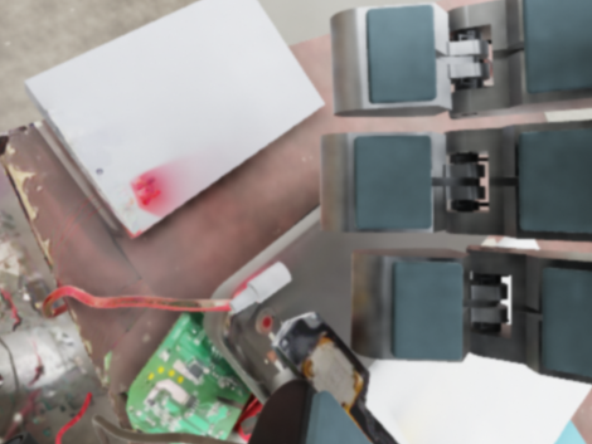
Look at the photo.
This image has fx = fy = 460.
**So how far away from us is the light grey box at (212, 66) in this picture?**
231 mm.

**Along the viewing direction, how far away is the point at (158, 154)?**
213 mm.

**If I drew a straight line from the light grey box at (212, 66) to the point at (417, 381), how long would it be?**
187 mm.

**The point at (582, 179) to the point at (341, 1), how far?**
877 mm.

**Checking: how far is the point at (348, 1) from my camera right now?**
859 mm.

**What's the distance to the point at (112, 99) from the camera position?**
205 mm.

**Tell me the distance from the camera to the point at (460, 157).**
119 mm.

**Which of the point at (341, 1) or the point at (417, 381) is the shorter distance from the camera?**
The point at (417, 381).

